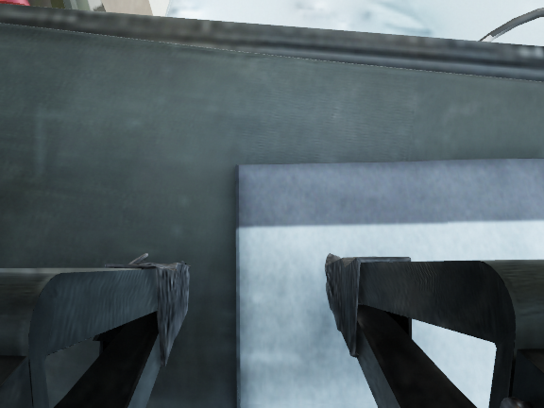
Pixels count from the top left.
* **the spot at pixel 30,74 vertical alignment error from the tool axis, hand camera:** 6 centimetres up
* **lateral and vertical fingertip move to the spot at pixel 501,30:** 11 centimetres to the right, 8 centimetres up
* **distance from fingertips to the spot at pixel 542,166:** 11 centimetres
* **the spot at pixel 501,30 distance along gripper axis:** 9 centimetres
